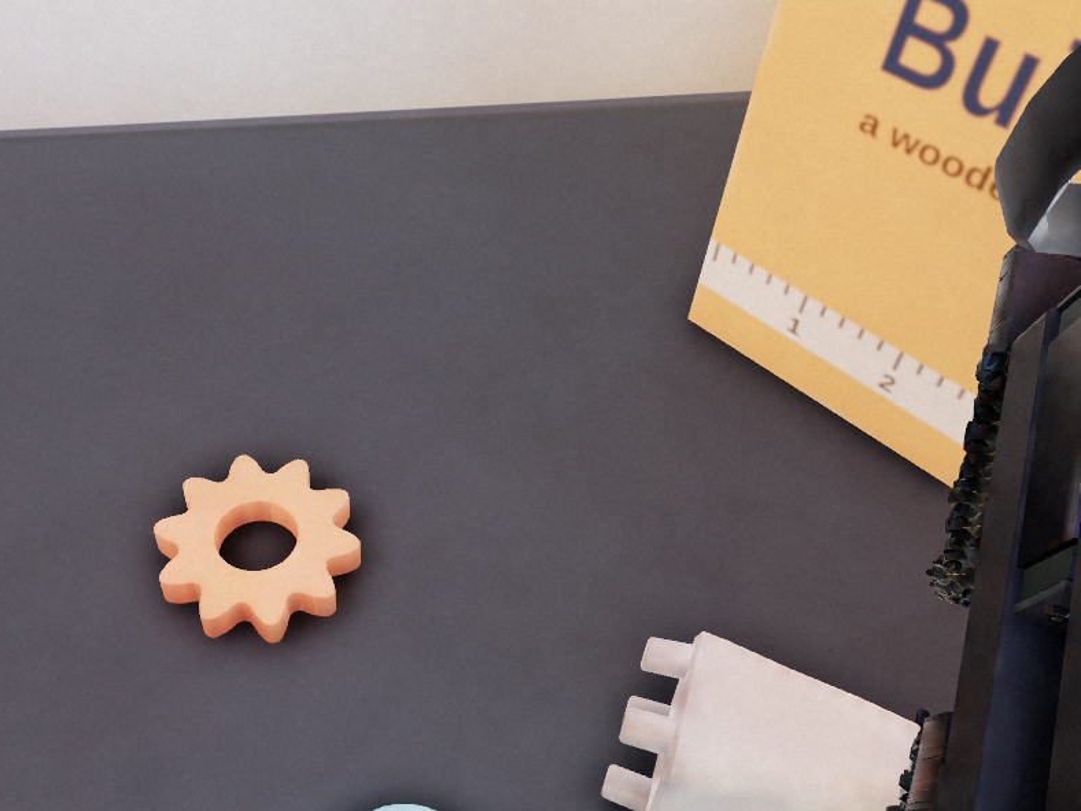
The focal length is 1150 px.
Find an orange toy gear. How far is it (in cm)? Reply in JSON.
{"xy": [283, 501], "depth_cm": 31.1}
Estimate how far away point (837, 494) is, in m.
0.324
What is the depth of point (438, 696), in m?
0.286
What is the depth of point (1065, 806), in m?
0.101
